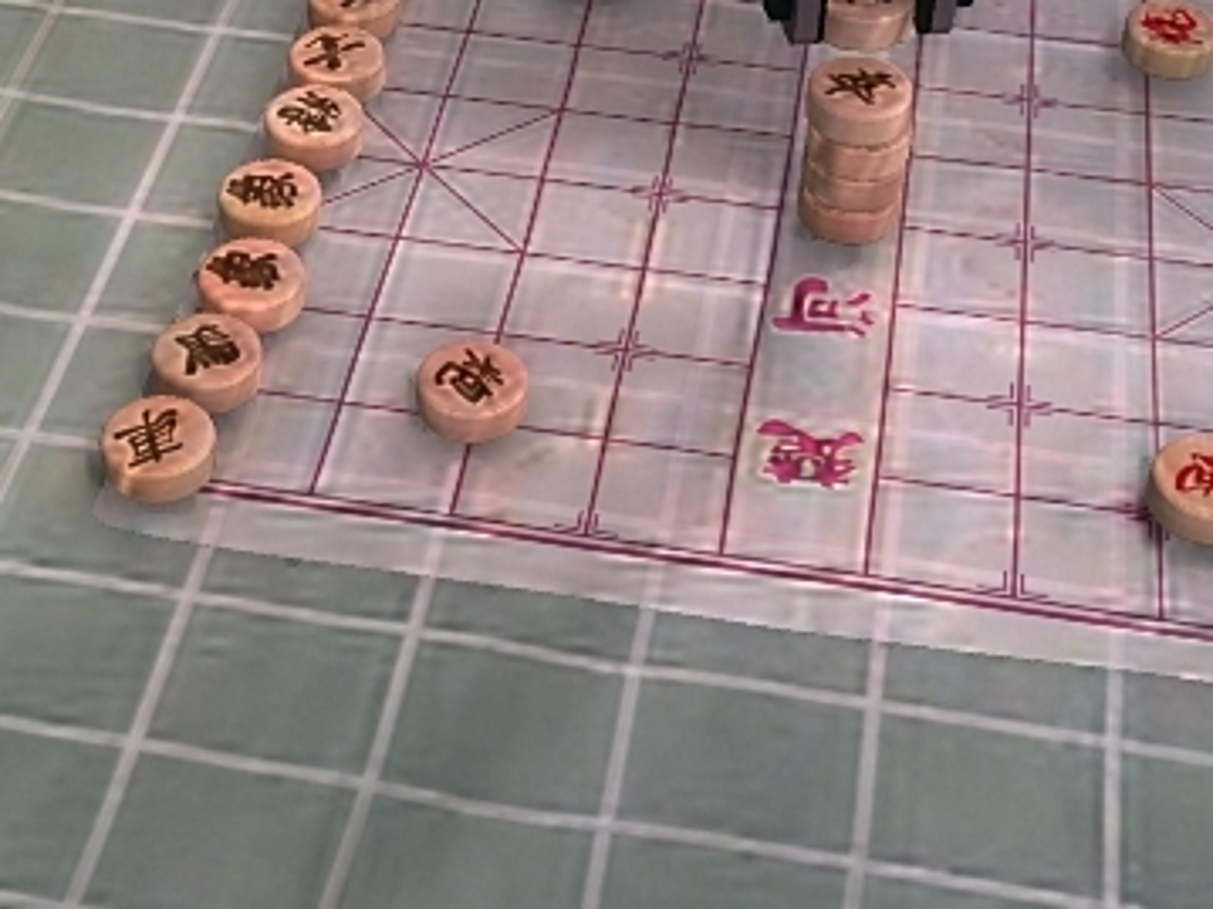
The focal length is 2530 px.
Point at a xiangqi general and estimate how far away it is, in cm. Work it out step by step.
Location: (302, 126)
Edges: (264, 128), (364, 128)
Apparent size = 364 - 264 = 100 px
Physical size ≈ 2.5 cm
Distance from the camera = focal length × physical size / apparent size = 2530 × 2.5 / 100 = 63.2 cm
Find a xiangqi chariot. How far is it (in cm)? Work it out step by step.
Location: (160, 427)
Edges: (102, 449), (216, 449)
Apparent size = 216 - 102 = 114 px
Physical size ≈ 2.4 cm
Distance from the camera = focal length × physical size / apparent size = 2530 × 2.4 / 114 = 53.3 cm
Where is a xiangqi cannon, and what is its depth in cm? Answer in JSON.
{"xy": [1197, 484], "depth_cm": 54.4}
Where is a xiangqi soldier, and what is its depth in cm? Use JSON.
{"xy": [873, 11], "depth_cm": 56.1}
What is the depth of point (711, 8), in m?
0.695
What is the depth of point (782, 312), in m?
0.600
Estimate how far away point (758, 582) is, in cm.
53.5
